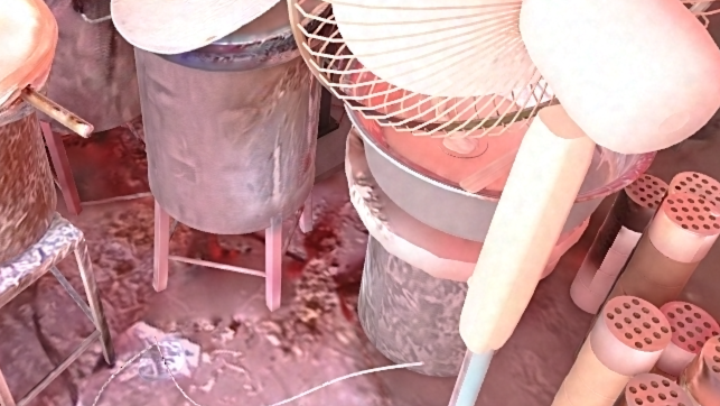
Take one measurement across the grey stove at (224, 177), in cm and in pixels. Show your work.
Real size ≈ 35.4 cm
Edge pixels: (149, 180), (314, 174)
Size in pixels = sqrt((314 - 149)^2 + (180 - 174)^2) = 165 px
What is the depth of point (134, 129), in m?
2.18
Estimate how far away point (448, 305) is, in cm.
145.4
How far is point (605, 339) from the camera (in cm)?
116.2
